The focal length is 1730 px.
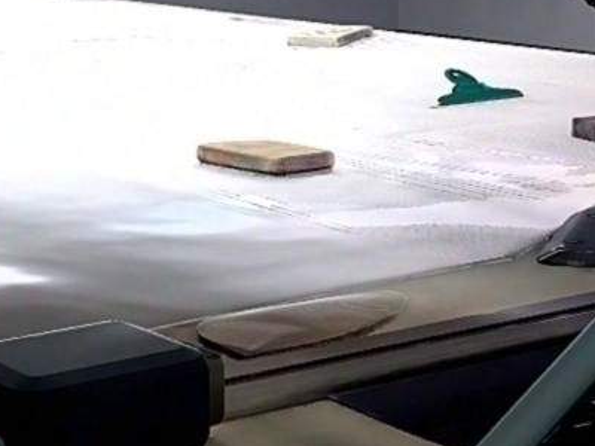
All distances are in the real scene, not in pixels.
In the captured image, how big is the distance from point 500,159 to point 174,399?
927mm

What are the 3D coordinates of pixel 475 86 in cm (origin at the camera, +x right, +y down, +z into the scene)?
(21.9, -16.7, 212.6)

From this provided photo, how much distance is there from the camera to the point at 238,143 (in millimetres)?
1693

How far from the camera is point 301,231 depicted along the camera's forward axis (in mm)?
1366

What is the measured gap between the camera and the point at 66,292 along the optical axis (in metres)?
1.177

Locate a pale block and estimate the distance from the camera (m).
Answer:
(347, 33), 2.844 m

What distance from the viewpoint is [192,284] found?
119.7 centimetres

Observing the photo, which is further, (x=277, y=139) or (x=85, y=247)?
(x=277, y=139)

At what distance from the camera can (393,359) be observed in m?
0.991

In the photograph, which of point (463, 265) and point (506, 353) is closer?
point (506, 353)

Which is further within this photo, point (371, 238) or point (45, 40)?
point (45, 40)

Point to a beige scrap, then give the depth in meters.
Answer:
(264, 330), 1.057 meters

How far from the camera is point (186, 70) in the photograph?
8.113 ft

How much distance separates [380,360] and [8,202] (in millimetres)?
593

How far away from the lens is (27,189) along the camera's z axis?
1.556m

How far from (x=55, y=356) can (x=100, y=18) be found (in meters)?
2.607

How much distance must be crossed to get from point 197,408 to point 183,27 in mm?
2387

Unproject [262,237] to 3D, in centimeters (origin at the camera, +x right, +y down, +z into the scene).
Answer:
(-2.7, 1.1, 134.5)

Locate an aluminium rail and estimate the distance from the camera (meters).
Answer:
(290,376), 0.958 meters

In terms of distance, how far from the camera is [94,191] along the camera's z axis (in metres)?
1.546
